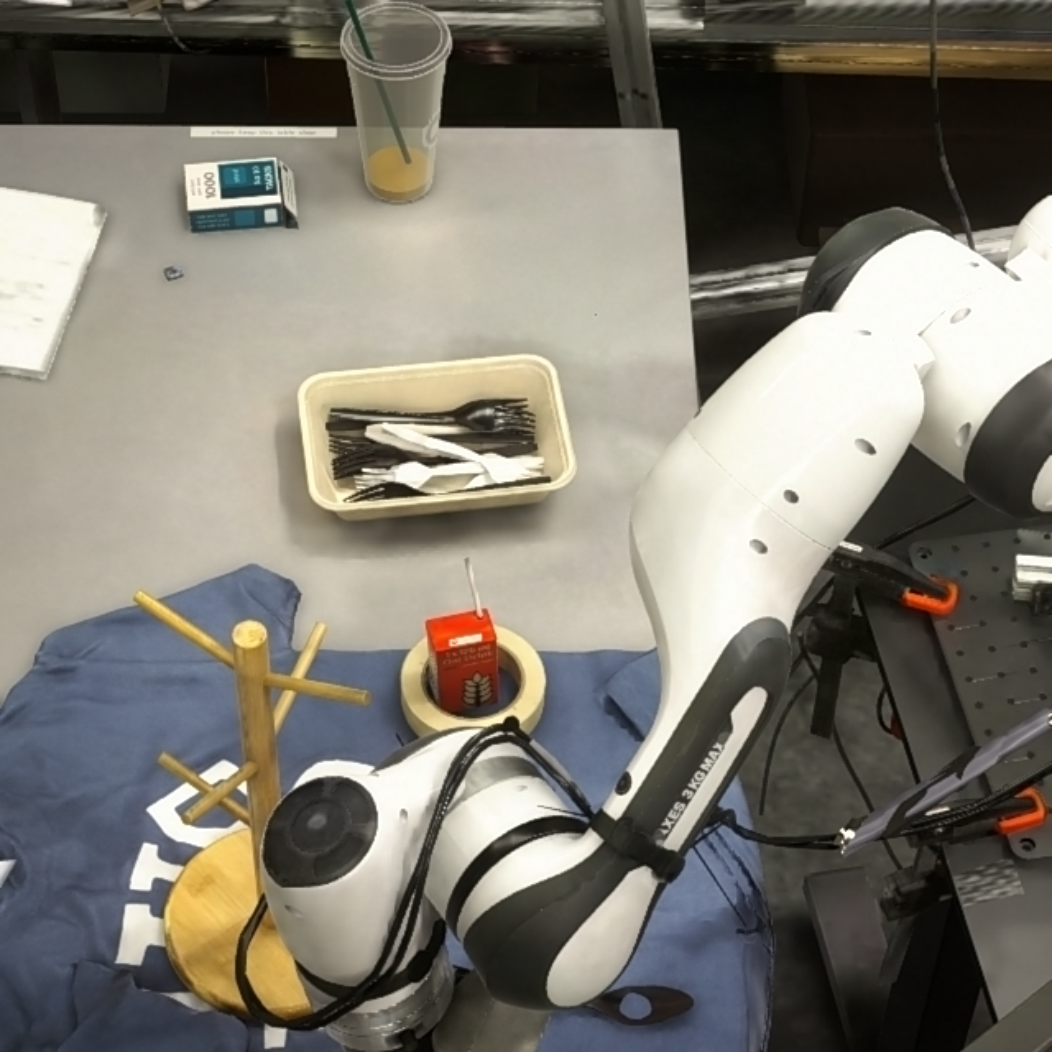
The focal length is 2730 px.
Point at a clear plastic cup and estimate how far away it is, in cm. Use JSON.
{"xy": [393, 107], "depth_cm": 241.5}
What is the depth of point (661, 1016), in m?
1.960
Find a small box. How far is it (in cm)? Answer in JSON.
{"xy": [252, 188], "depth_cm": 249.3}
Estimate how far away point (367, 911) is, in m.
1.522
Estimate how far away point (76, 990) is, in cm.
196.0
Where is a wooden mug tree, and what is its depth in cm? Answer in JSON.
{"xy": [199, 899], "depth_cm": 200.7}
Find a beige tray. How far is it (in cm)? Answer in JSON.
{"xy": [539, 392], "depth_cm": 232.4}
